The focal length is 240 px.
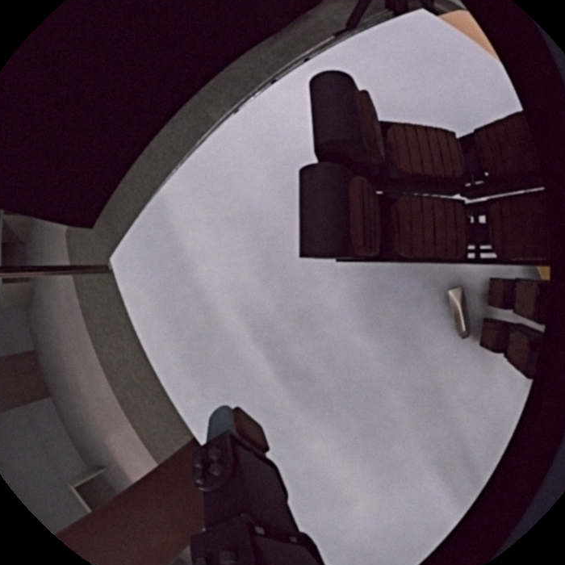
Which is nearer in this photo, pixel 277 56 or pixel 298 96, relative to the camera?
pixel 298 96

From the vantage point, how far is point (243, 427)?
0.261ft

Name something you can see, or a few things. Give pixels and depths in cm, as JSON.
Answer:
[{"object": "small metallic faceted rod", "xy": [457, 307], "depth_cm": 13.3}]

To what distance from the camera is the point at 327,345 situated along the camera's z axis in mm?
174

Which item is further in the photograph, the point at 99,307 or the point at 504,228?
the point at 99,307

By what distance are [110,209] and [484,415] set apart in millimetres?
1785

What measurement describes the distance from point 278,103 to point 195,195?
115mm

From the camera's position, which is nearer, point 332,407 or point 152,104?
point 332,407

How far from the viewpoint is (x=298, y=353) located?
0.599 ft

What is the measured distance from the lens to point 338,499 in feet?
0.582

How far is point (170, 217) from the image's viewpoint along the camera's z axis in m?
0.223

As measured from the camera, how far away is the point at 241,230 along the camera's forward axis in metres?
0.193

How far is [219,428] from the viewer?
0.270 feet

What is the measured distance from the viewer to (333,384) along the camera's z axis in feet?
0.570

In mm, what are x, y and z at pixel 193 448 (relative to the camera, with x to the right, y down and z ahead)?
(-188, 348, 403)

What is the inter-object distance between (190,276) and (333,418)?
0.178 meters

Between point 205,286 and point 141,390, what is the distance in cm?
146.0

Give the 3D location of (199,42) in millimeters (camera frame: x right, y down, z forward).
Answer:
(-388, -1075, 662)
